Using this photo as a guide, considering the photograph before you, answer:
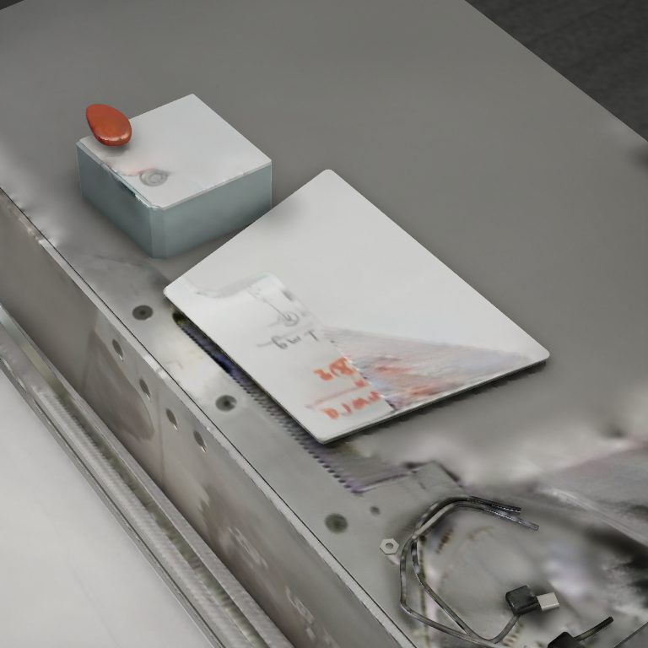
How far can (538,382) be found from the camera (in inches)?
50.72

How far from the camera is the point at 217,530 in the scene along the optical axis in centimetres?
133.6

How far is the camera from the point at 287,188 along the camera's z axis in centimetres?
142.5

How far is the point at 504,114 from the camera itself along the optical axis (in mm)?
1496

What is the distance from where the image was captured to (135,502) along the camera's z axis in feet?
4.60

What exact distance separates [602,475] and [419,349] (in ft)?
0.56

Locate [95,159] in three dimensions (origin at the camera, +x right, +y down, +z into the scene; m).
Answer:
(-0.186, -0.134, 1.354)

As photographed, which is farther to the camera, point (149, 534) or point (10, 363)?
point (10, 363)

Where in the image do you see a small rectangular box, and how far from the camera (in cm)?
[170, 159], 135.5 cm

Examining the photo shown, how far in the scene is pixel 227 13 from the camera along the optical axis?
1582 millimetres

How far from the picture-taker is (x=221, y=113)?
148.7 centimetres

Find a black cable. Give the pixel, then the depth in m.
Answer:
[528, 603], 1.143 m

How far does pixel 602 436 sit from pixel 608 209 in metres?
0.25

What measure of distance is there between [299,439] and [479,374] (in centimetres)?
14.8

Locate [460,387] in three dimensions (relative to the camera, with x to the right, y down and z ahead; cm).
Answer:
(10.3, 4.8, 126.1)

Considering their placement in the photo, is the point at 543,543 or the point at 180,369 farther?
the point at 180,369

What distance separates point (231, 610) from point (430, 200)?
15.10 inches

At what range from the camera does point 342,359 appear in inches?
50.29

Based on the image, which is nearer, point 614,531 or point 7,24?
point 614,531

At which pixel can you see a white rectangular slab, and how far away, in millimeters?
(327,332), 1295 millimeters
